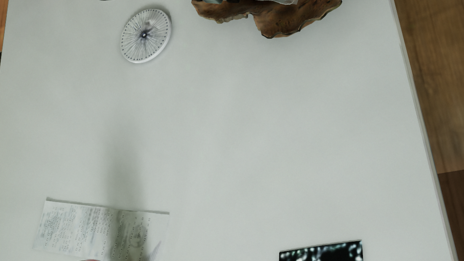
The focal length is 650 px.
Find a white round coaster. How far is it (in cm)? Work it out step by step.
Pixel: (153, 29)
Edge pixels: (126, 58), (164, 13)
Size in the image = sqrt((164 - 126)^2 + (58 - 13)^2) = 59 px
True size ≈ 10.2 cm
Depth = focal length * true size / size in the image = 650 * 10.2 / 59 = 112.4 cm
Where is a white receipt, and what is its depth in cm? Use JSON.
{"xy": [124, 244], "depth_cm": 95.3}
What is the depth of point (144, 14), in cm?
113.8
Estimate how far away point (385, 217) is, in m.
0.782
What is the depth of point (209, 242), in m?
0.887
